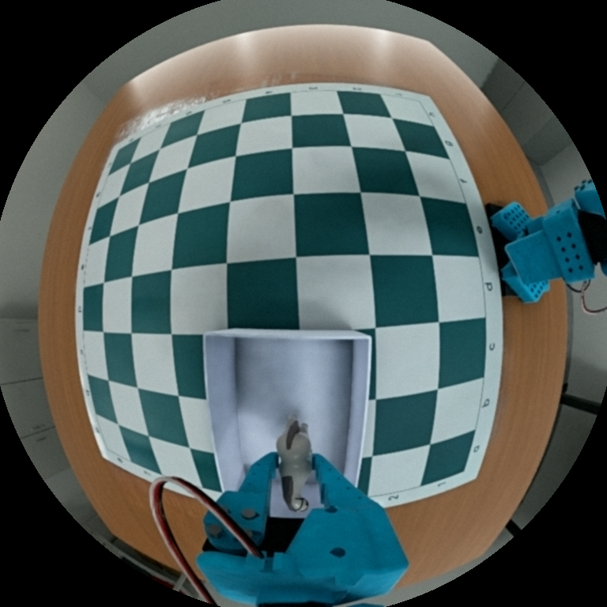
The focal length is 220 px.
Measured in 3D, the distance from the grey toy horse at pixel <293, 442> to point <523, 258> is 0.215 m.
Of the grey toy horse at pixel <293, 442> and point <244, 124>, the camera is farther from point <244, 124>.
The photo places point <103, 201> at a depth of 0.187 m.
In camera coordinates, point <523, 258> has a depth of 0.106 m.
